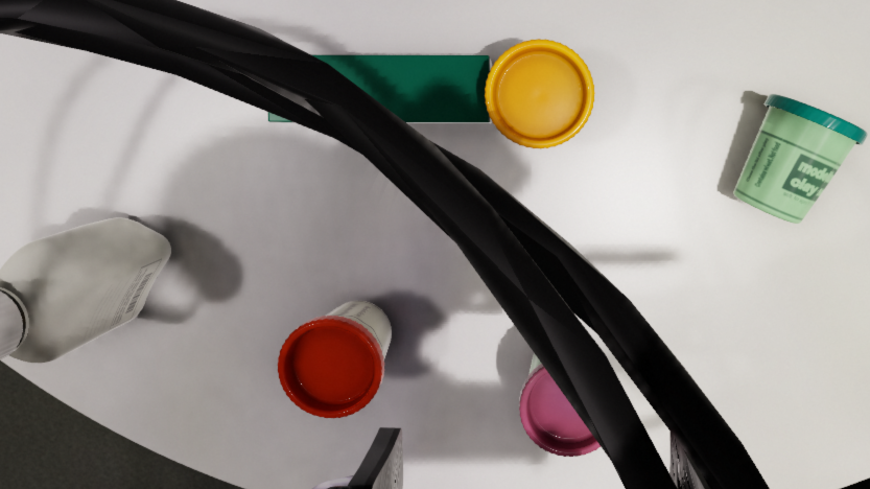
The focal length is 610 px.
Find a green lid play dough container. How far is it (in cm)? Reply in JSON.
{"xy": [808, 162], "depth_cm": 29.6}
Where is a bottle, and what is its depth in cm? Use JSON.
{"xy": [95, 260], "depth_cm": 28.4}
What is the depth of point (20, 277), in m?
0.26
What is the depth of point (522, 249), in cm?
5.4
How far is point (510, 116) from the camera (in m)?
0.29
